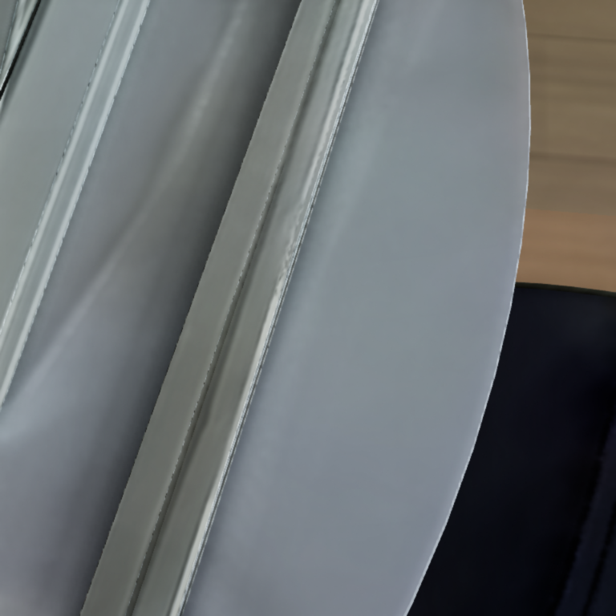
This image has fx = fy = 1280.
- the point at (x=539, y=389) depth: 84 centimetres
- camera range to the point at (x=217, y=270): 54 centimetres
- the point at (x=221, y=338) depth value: 53 centimetres
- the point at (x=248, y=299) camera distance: 53 centimetres
